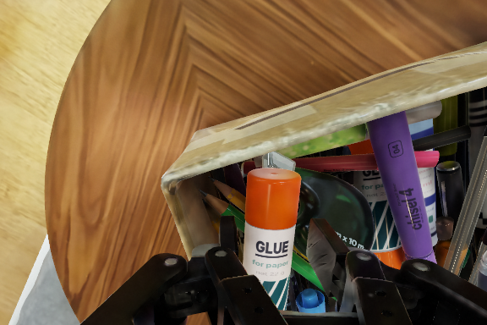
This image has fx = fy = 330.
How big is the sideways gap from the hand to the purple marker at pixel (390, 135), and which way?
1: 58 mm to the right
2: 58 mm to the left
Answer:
1: 58 mm to the right
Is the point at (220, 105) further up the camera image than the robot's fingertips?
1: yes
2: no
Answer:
1: yes
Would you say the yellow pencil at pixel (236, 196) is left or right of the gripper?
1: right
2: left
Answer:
2: left
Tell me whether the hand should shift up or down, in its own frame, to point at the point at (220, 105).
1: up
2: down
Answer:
1: up
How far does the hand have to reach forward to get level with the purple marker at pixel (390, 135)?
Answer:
10 mm
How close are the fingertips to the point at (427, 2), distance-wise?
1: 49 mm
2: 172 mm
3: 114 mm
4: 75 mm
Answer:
2: 172 mm
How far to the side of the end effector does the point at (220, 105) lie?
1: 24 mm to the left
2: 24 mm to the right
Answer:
1: 24 mm to the left
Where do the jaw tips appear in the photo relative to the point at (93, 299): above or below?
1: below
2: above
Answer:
2: above
